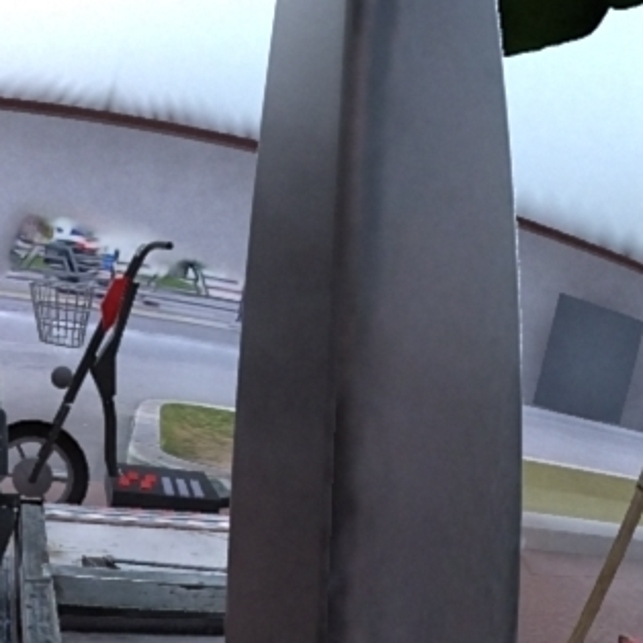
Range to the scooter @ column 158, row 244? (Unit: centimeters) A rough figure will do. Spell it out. One hundred eighty-nine centimetres.
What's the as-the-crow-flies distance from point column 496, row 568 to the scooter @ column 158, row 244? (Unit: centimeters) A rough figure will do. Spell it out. One hundred eighty-nine centimetres.
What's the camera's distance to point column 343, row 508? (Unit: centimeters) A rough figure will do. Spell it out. Seven centimetres.
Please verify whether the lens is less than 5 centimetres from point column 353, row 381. No.
